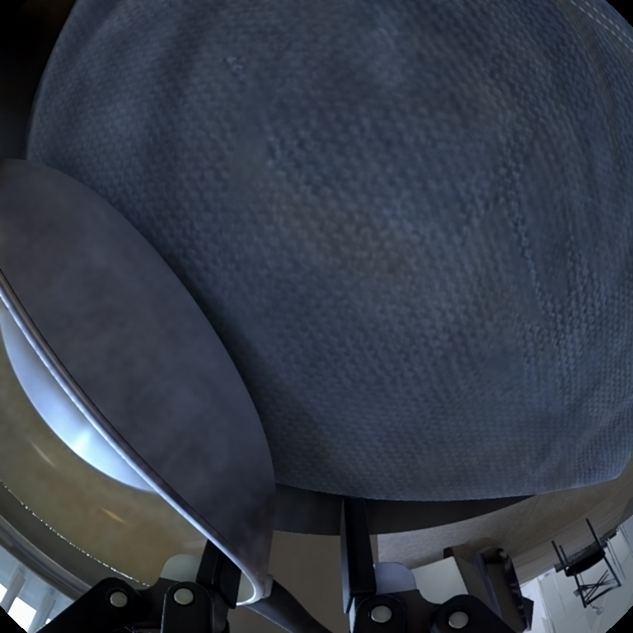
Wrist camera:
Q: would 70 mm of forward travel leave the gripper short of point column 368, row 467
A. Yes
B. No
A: B
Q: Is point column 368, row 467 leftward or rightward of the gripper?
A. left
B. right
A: B
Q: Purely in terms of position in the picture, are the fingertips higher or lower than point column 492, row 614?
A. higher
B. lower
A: A
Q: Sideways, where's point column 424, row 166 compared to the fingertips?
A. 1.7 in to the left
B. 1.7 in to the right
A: B
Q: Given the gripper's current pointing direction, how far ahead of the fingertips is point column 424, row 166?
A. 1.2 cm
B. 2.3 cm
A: B
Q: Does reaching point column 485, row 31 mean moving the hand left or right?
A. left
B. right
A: B
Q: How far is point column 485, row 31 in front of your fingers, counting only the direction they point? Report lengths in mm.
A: 12 mm
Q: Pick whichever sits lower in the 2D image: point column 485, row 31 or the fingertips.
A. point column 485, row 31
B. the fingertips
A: B
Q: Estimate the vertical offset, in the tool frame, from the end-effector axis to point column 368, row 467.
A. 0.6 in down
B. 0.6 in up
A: A
